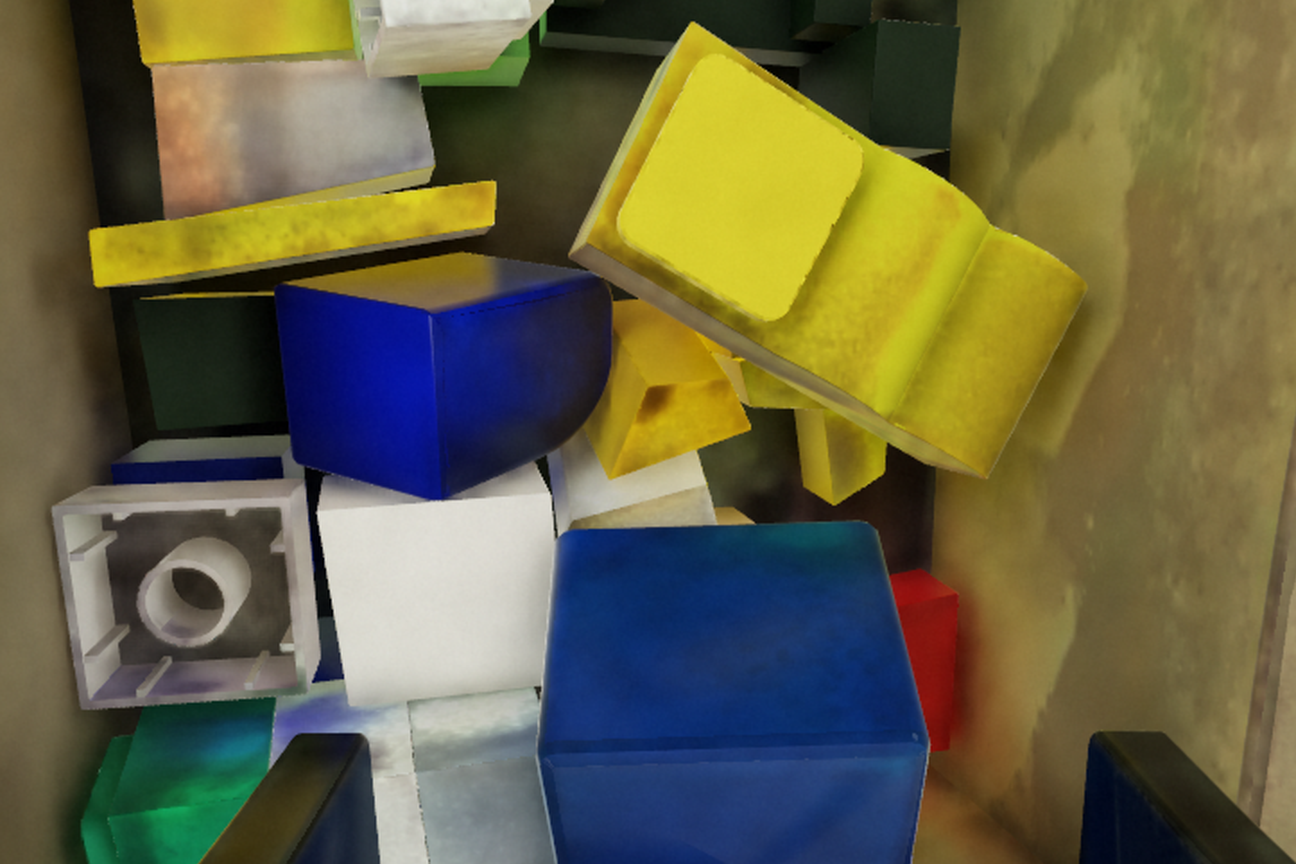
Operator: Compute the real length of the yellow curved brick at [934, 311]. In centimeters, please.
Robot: 6.9 centimeters
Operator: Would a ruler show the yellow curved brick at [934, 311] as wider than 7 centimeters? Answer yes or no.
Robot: No
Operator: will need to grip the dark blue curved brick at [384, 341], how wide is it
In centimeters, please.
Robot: 5.3 centimeters
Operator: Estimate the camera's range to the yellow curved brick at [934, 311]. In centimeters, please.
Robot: 16.6 centimeters
